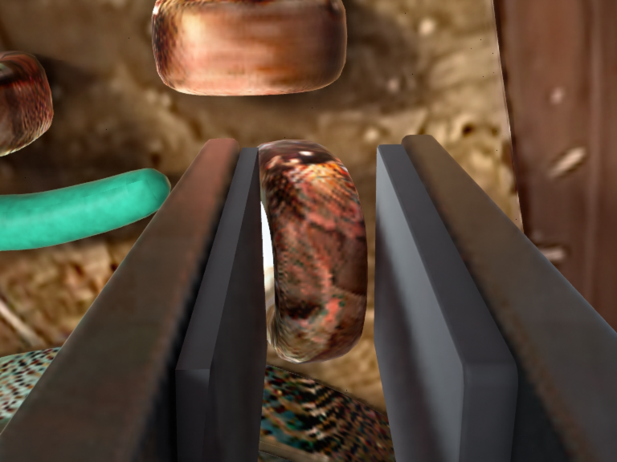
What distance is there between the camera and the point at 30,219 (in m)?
0.117

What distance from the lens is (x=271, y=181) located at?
0.291 ft

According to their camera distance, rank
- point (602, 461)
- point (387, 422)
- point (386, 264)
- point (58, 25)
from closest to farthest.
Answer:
point (602, 461) < point (386, 264) < point (58, 25) < point (387, 422)

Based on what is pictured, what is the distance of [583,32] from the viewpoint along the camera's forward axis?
12.1 cm

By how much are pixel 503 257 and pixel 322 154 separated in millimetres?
44

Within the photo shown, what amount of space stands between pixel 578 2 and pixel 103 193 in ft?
0.279

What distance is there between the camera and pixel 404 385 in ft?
0.219

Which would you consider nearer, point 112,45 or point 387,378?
point 387,378

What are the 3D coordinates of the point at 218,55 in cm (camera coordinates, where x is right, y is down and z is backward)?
(-1.2, -2.3, -9.4)

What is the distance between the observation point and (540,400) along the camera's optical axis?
0.122 feet

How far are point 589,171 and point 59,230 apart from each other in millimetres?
94

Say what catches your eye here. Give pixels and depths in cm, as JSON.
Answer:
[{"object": "teal handled needle nose pliers", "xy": [47, 209], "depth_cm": 11.7}]

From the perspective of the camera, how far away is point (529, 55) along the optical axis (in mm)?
123

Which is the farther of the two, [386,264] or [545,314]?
[386,264]

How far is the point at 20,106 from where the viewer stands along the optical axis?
4.10 inches

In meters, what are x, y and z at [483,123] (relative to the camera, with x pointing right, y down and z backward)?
(0.031, -0.019, -0.125)

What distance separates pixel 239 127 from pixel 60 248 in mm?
41

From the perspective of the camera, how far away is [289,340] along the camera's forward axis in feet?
0.297
